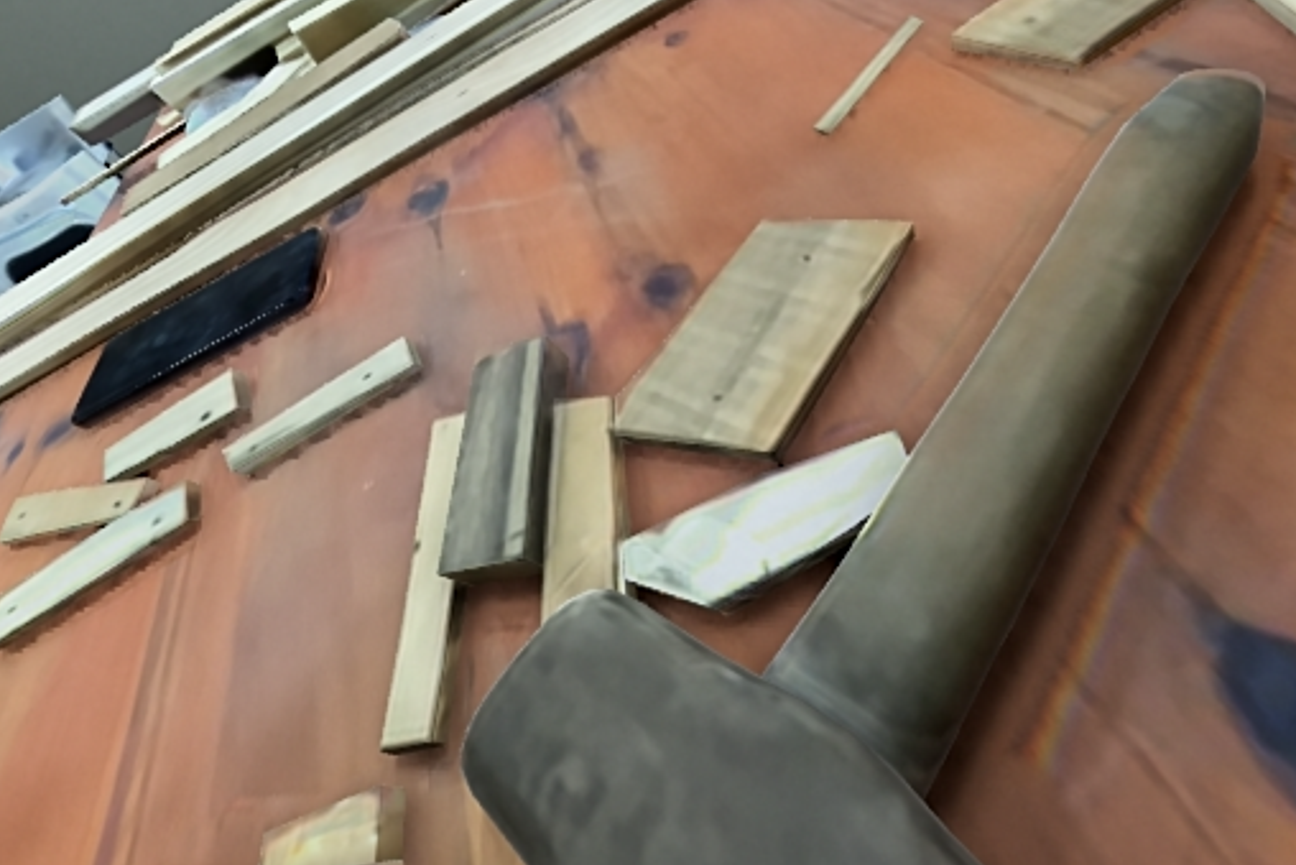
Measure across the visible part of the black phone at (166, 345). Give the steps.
True size ≈ 15.7 cm
Edges: (81, 393), (323, 259)
Apparent size = √((323 - 81)² + (393 - 259)²) = 277 px
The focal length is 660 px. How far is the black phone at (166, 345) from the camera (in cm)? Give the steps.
Distance from the camera = focal length · true size / apparent size = 660 · 15.7 / 277 = 37.4 cm
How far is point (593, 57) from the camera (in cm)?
42.2
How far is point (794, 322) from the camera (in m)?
0.215
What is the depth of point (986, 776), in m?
0.133
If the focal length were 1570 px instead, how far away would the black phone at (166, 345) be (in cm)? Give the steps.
Distance from the camera = focal length · true size / apparent size = 1570 · 15.7 / 277 = 89.0 cm
